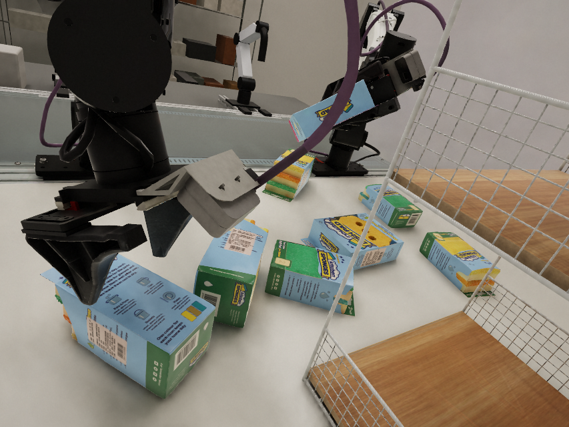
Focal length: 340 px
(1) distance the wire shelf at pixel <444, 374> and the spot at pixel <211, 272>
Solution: 29.5 cm
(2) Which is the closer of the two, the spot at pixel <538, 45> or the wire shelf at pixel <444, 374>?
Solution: The wire shelf at pixel <444, 374>
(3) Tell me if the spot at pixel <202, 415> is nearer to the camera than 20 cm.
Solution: No
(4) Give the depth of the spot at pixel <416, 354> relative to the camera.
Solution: 41.9 cm
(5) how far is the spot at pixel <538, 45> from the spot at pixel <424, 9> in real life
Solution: 36.9 cm
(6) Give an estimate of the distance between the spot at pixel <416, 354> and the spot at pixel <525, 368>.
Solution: 15.2 cm
